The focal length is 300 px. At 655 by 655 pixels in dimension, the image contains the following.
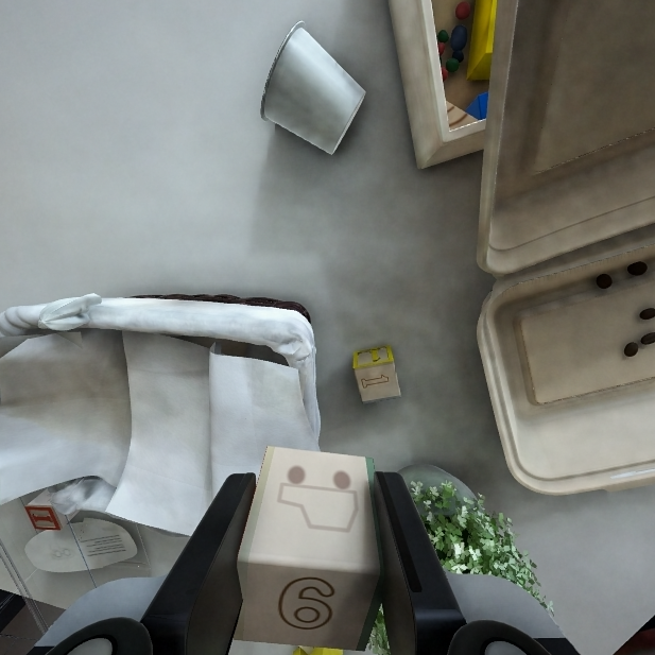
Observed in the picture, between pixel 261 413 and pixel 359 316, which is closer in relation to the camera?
pixel 261 413

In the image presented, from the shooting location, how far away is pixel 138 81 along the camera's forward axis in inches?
8.00

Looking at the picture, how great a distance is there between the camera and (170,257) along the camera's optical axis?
0.238 metres

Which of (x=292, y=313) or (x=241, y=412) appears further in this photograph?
(x=292, y=313)

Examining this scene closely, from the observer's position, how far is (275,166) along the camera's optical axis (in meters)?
0.210

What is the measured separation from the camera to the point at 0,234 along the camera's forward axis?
0.247 metres

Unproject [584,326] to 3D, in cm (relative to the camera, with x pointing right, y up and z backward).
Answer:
(18.2, 0.1, -21.4)

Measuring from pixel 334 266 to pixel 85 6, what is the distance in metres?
0.225

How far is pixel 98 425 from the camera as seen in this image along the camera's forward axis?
0.665ft

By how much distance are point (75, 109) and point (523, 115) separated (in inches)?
10.94

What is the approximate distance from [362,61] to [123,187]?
185 millimetres

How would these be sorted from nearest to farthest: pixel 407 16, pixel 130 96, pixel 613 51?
pixel 613 51
pixel 407 16
pixel 130 96

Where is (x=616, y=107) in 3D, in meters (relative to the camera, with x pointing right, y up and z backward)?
(0.125, 0.095, -0.131)

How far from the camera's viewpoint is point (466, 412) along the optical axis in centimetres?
25.1

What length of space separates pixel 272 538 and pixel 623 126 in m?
0.213

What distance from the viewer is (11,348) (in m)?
0.155

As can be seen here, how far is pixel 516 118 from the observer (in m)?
0.133
